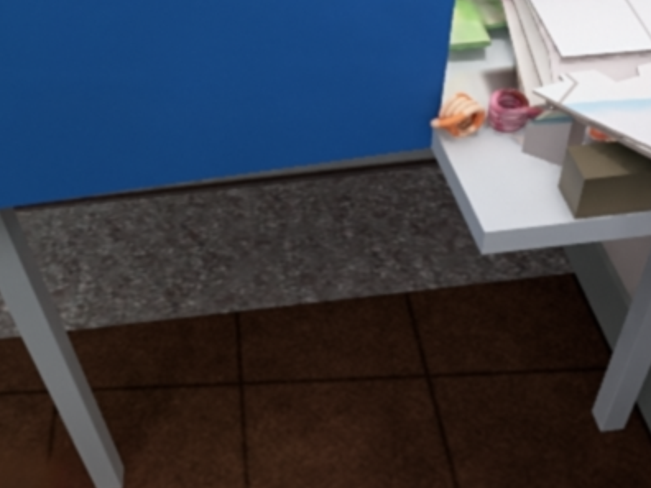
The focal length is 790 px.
the point at x=110, y=150 observed depth - 26 in
the point at x=533, y=449 observed depth - 47 in
the plum coiled toy at pixel x=512, y=114 observed depth - 26 in
the orange coiled toy at pixel x=464, y=107 observed depth - 26 in
the point at x=439, y=465 observed depth - 46 in
